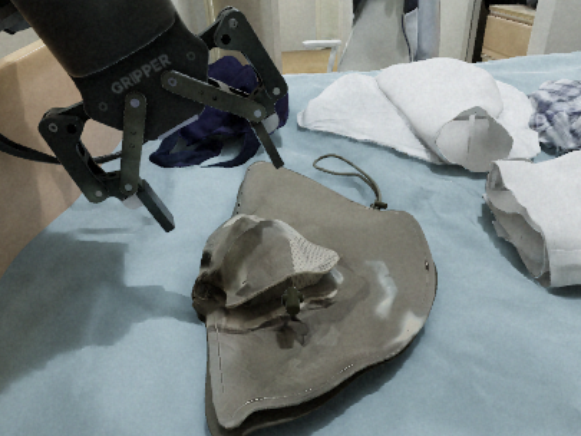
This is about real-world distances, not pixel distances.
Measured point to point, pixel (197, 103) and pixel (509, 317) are 26.9 cm apart.
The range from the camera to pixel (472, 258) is 43.9 cm.
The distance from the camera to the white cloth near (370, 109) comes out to 72.9 cm.
